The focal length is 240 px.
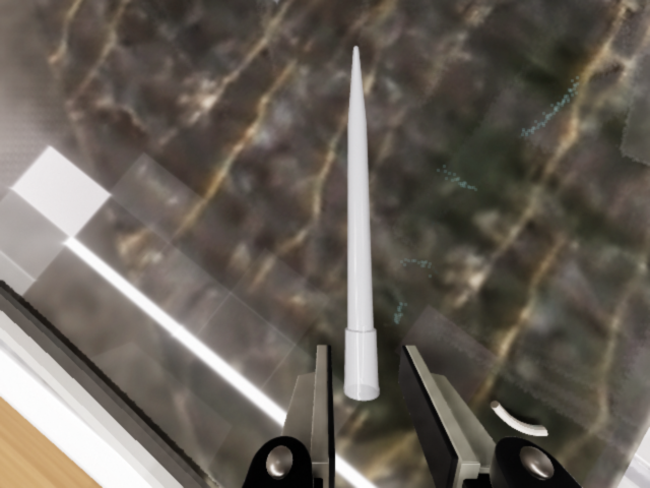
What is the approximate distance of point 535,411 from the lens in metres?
0.102

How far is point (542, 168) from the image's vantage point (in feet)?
0.365

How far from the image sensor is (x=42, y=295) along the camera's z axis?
0.106 m

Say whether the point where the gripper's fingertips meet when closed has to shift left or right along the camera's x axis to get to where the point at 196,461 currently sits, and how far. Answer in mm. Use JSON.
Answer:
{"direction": "left", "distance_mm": 69}

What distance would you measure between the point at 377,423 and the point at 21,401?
15.3 cm

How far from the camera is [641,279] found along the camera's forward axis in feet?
0.351

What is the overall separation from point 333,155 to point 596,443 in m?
0.167

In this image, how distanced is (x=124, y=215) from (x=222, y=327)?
6.8cm

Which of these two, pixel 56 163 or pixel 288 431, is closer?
pixel 288 431

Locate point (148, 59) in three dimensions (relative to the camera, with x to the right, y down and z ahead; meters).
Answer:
(-0.085, -0.089, 0.116)

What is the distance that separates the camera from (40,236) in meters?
0.109

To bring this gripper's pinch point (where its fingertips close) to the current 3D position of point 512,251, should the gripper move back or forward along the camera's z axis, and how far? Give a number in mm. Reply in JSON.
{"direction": "forward", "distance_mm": 19}

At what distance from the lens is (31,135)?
113 millimetres

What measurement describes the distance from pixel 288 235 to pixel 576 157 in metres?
0.138

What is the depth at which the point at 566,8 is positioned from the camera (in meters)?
0.118

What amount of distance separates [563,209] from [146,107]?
20.0cm

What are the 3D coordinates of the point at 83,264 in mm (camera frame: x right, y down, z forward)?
(-108, 9, 107)

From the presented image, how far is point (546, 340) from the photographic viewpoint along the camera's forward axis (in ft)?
0.343

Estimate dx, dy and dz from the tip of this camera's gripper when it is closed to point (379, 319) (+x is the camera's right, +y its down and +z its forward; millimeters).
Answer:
(9, -13, 16)

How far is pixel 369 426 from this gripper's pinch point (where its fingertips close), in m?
0.034

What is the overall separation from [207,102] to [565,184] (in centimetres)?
17.1

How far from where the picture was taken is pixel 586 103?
0.114 metres

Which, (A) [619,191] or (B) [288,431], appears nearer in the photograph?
(B) [288,431]

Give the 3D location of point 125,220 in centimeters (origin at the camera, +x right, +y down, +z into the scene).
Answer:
(-9.1, -1.1, 10.9)
